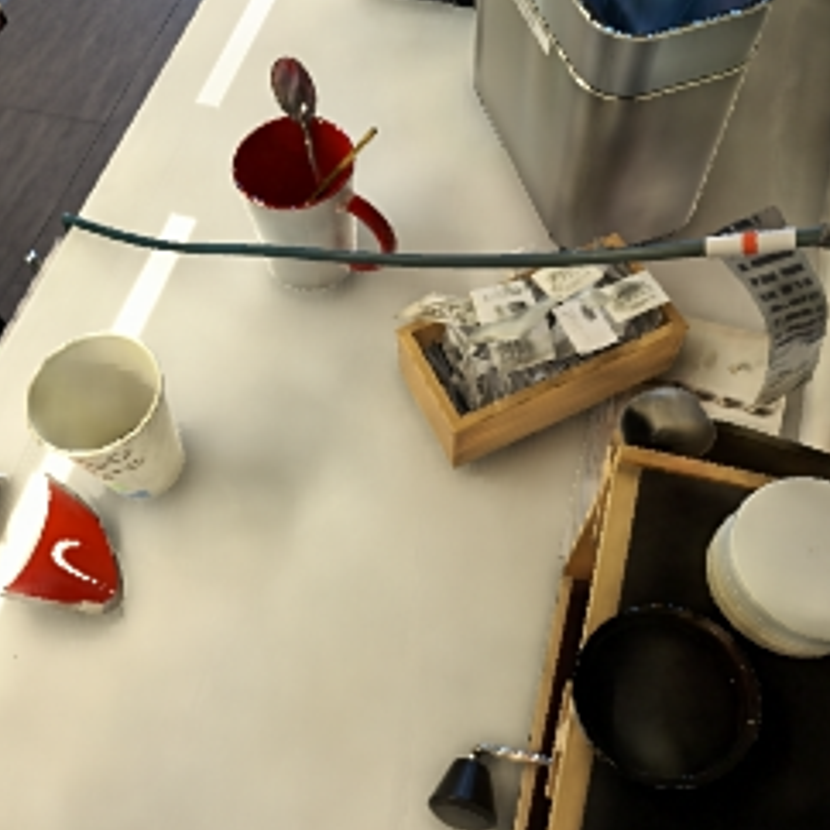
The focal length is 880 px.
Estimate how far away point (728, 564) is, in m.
0.353
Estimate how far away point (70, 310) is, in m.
0.728
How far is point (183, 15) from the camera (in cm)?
221.7
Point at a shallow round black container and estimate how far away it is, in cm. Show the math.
Position in the image: (632, 708)
Endpoints: (573, 696), (760, 696)
Size in the image = 760 - 573 = 187 px
Physical size: about 7.0 cm
Distance from the camera = focal length * physical size / size in the image = 880 * 7.0 / 187 = 32.9 cm
